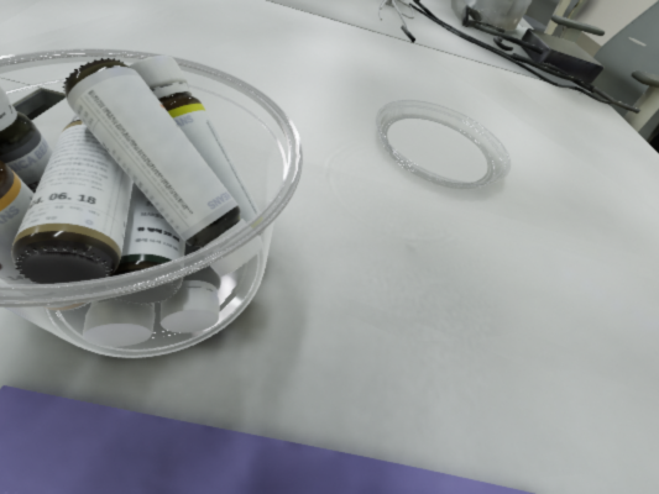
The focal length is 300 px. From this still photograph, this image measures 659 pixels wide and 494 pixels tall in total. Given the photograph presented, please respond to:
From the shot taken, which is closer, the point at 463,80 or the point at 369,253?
the point at 369,253

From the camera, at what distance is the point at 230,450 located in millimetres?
108

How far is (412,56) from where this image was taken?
41.0 cm

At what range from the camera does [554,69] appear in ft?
1.545

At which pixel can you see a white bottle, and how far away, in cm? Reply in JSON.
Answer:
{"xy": [160, 147], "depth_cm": 10.0}

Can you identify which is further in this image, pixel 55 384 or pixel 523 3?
pixel 523 3

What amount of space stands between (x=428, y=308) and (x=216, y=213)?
11.9 centimetres

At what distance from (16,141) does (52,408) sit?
0.089 m

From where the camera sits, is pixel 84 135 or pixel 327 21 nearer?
pixel 84 135

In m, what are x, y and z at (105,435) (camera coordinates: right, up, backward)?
(-0.076, -0.064, -0.105)

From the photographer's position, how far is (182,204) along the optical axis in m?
0.104

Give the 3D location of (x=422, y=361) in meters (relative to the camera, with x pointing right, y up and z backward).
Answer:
(0.045, -0.055, -0.145)

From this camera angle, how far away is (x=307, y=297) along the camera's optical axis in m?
0.155

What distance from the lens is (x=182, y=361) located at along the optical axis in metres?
0.126

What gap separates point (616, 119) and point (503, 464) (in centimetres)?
52.3

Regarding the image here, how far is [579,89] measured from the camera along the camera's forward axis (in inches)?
18.14

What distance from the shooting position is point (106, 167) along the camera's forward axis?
0.103 metres

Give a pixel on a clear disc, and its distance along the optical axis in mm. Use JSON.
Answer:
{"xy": [443, 136], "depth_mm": 283}
